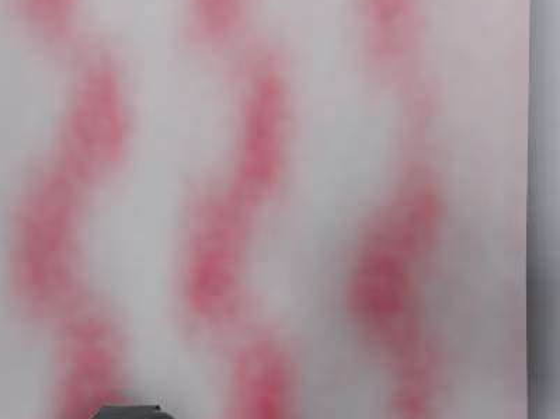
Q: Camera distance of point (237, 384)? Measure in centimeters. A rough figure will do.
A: Roughly 12 centimetres.
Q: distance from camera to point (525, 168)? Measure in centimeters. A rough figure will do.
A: Point (525, 168) sits about 11 centimetres away.
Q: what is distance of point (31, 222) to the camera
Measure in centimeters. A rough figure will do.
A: Its depth is about 12 centimetres.
